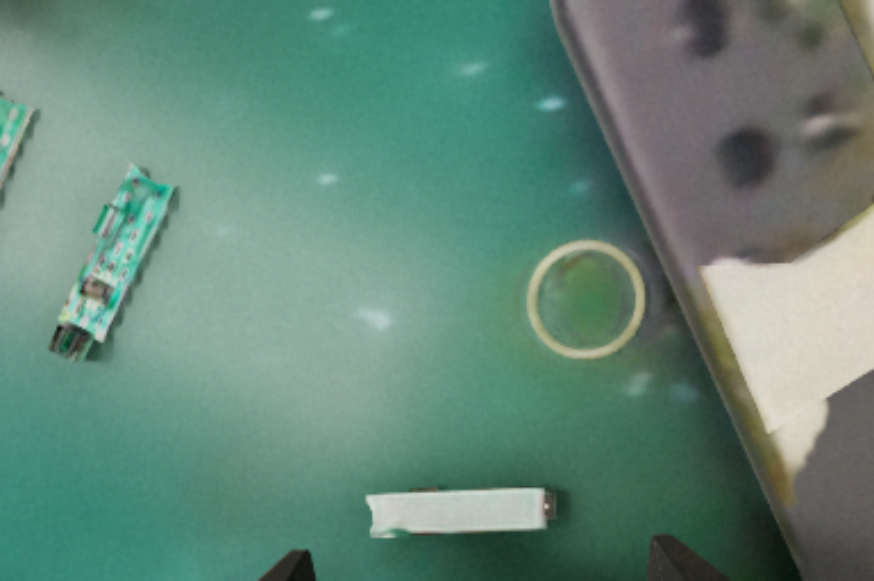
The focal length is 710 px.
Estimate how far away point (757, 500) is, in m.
0.144
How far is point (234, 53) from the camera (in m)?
0.124
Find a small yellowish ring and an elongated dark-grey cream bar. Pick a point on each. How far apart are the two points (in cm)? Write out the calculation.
Small yellowish ring: pixel (568, 352), depth ≈ 13.5 cm
Elongated dark-grey cream bar: pixel (698, 46), depth ≈ 11.6 cm
Difference across the image ≈ 5.2 cm
Depth difference = 13.5 - 11.6 = 1.9 cm
Straight-line distance = √(difference across the image² + depth difference²) = √(5.2² + 1.9²) = 5.5 cm
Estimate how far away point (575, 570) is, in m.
0.145
